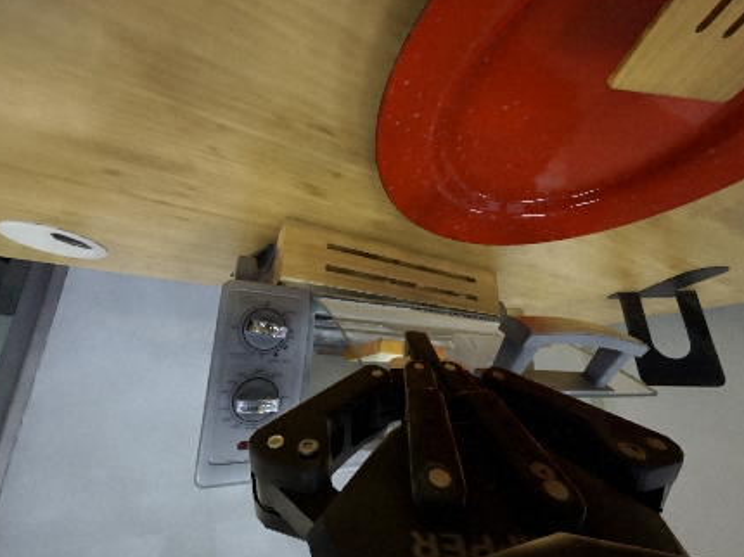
The lateral shift required before the jaws line up with the point at x=295, y=45 is six centimetres left.
Depth-wise, along the approach, the point at x=293, y=248 lies in front of the fingers by fourteen centimetres.
Depth aside, aligning with the point at x=293, y=248 needs a move of ten centimetres left and four centimetres up.
